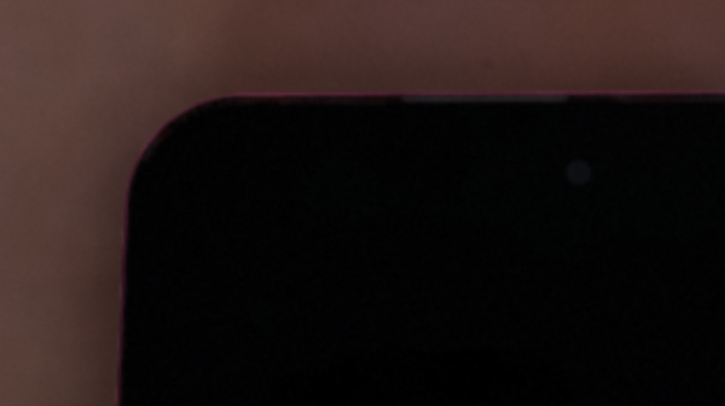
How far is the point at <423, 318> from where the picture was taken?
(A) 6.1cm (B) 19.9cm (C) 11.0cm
(C) 11.0cm
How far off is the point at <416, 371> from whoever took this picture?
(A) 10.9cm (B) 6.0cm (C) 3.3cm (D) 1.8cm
(A) 10.9cm
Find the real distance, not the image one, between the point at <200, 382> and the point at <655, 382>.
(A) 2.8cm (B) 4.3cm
(B) 4.3cm
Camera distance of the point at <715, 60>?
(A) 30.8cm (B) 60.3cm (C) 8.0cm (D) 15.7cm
(D) 15.7cm
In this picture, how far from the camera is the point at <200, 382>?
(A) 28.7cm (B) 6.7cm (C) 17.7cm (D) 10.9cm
(D) 10.9cm
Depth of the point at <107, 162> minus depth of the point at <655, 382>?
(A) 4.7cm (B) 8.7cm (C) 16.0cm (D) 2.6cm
(A) 4.7cm
